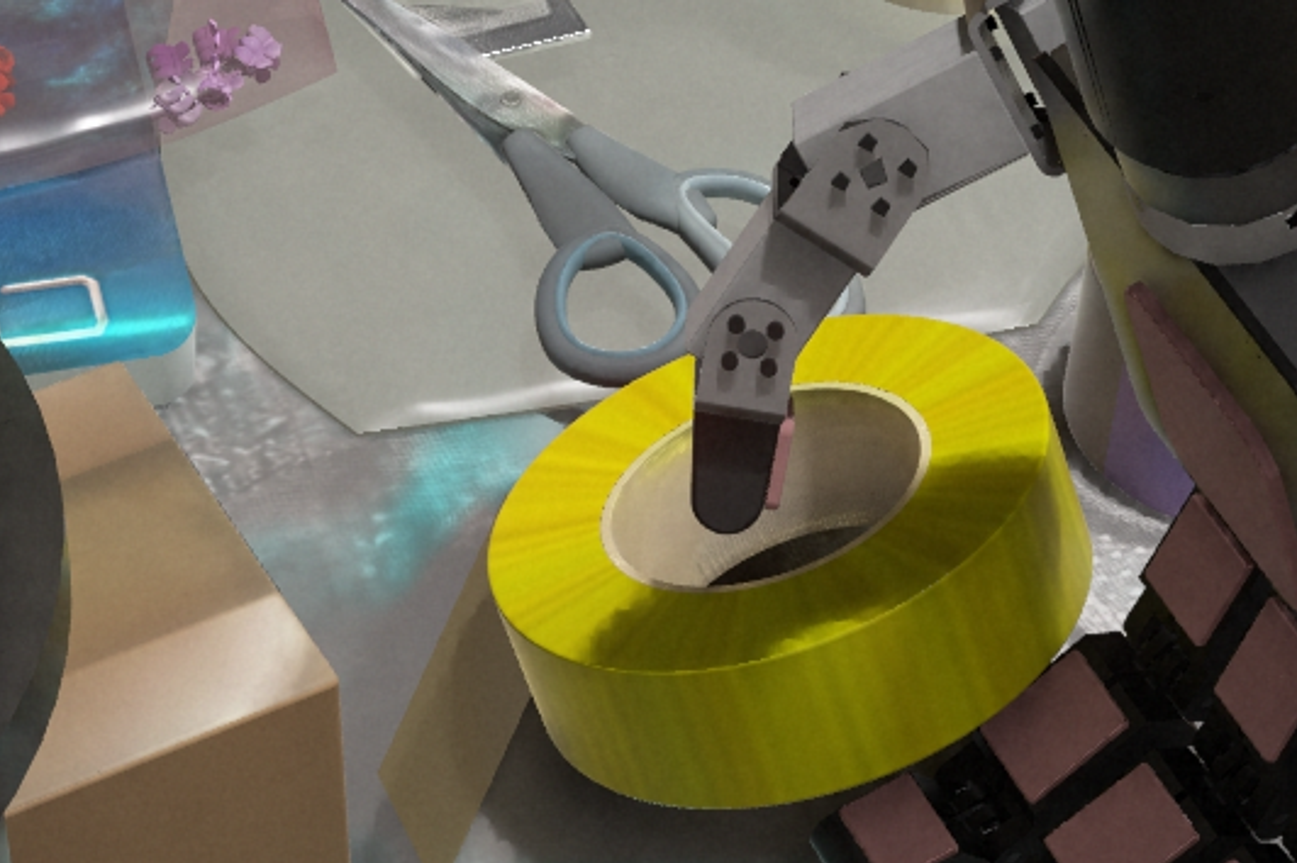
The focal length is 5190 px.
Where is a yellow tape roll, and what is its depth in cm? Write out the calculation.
Location: (966, 627)
Edge pixels: (426, 663), (1074, 489)
Apparent size = √((1074 - 426)² + (663 - 489)²) = 671 px
True size ≈ 15.6 cm
Depth = focal length × true size / apparent size = 5190 × 15.6 / 671 = 120.7 cm
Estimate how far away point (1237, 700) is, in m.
1.144
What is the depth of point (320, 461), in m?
1.293
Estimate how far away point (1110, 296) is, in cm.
109.4
